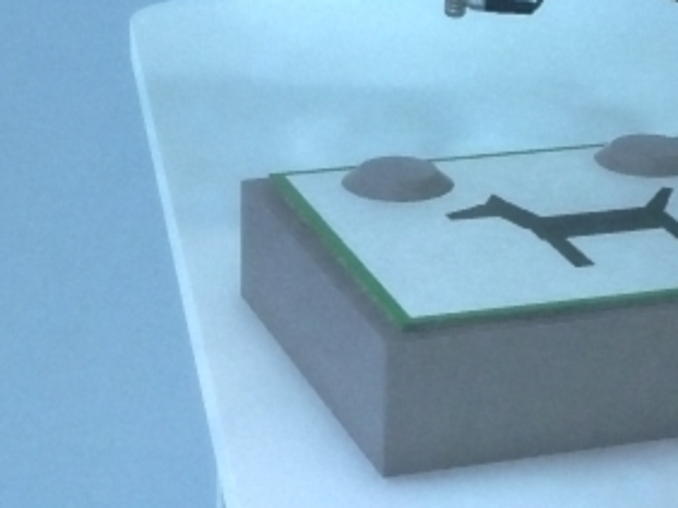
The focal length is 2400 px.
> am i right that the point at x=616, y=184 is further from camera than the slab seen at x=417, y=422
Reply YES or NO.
YES
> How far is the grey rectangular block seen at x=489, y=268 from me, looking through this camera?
approx. 956 mm
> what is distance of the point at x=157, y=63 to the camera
approx. 1426 mm
